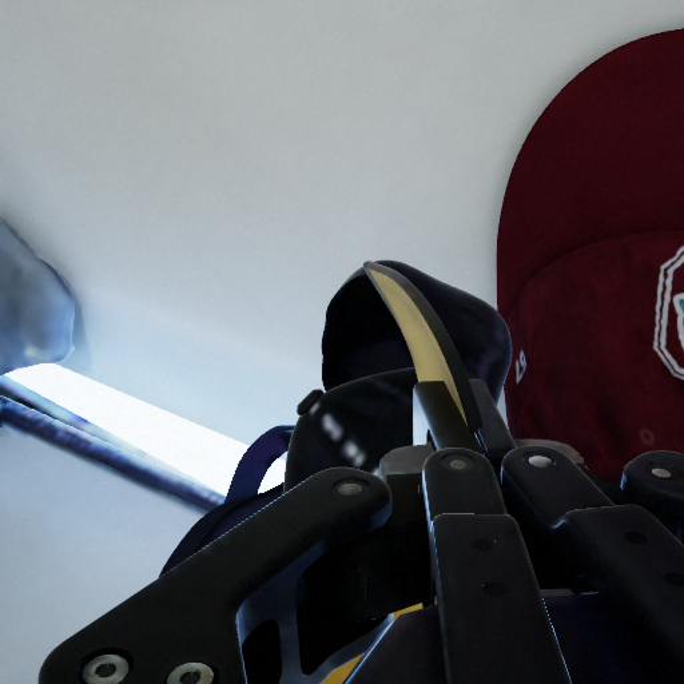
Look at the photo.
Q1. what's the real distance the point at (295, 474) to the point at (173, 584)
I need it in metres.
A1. 0.207 m

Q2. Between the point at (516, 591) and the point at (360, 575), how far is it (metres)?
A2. 0.037 m

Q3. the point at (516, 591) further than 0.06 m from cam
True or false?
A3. True

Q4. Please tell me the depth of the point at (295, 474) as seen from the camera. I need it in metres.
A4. 0.302 m

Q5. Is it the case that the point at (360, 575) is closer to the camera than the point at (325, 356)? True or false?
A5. True

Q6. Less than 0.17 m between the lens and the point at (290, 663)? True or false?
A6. True

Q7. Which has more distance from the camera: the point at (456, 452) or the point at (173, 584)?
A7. The point at (456, 452)

